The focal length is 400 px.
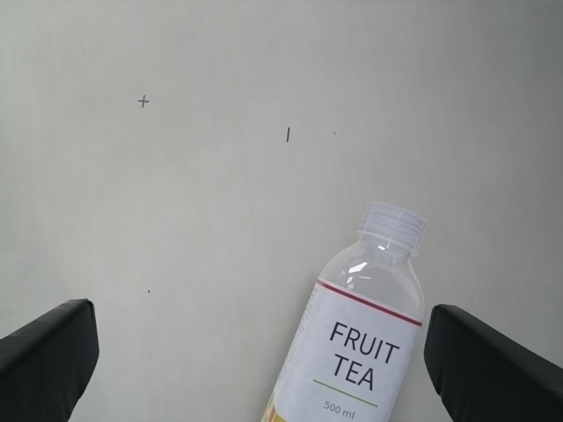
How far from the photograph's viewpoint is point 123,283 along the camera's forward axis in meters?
0.276

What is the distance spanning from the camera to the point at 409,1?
300 millimetres

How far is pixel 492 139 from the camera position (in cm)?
29.0

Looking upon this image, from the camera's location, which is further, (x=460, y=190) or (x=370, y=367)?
(x=460, y=190)

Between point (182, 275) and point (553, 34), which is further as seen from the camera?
point (553, 34)

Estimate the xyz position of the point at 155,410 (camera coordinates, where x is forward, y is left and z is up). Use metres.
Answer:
(0.268, 0.085, -0.135)

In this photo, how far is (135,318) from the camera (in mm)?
274

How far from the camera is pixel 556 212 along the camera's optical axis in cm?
28.6

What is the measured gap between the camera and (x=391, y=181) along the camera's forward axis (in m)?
0.286

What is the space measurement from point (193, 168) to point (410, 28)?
0.193 m

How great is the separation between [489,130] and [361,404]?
0.211 metres

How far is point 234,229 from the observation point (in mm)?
281

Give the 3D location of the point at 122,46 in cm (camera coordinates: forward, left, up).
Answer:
(29.3, 11.7, 12.1)

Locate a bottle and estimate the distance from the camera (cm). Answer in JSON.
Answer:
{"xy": [366, 316], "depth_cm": 21.7}

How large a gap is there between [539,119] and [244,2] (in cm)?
23.5

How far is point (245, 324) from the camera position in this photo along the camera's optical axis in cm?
27.4

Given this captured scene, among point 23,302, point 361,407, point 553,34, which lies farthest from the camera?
point 553,34
